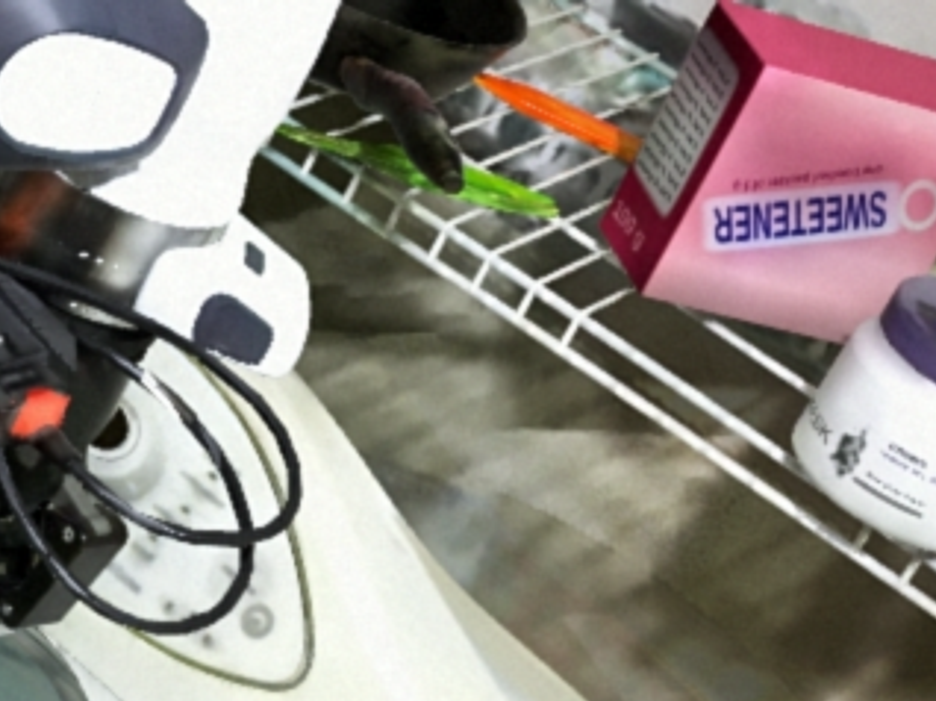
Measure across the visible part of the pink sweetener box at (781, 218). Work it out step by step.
Actual size ≈ 14.4 cm
Opposite edges: (752, 323), (835, 29)
Size in the image = √((835 − 752)² + (323 − 29)²) = 305 px
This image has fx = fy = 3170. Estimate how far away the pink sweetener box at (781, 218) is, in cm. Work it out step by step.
Depth = focal length × actual size ÷ size in the image = 3170 × 14.4 ÷ 305 = 149.7 cm
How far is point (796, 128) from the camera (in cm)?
148.0
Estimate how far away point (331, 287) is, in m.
2.000
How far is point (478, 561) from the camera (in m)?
2.001
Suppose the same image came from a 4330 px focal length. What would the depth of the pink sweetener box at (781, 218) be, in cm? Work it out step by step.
Depth = focal length × actual size ÷ size in the image = 4330 × 14.4 ÷ 305 = 204.4 cm
